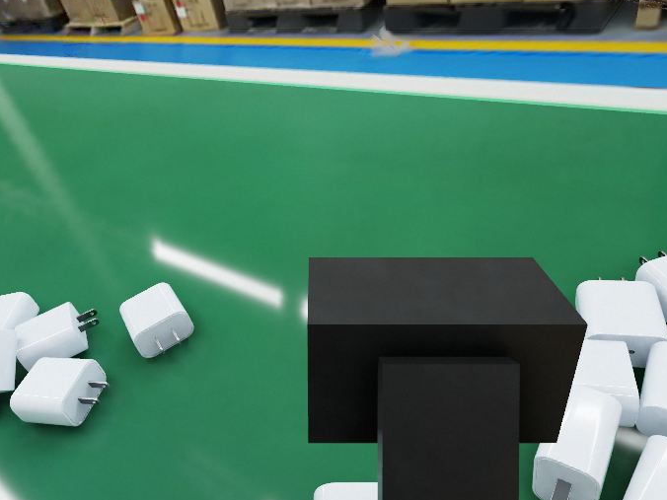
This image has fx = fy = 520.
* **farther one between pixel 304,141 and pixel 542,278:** pixel 304,141
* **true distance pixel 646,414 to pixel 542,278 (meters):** 0.218
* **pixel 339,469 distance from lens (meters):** 0.290
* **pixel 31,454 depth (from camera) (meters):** 0.337
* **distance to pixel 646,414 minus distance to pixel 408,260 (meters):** 0.164
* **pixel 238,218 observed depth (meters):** 0.502
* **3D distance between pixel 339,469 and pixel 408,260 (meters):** 0.225
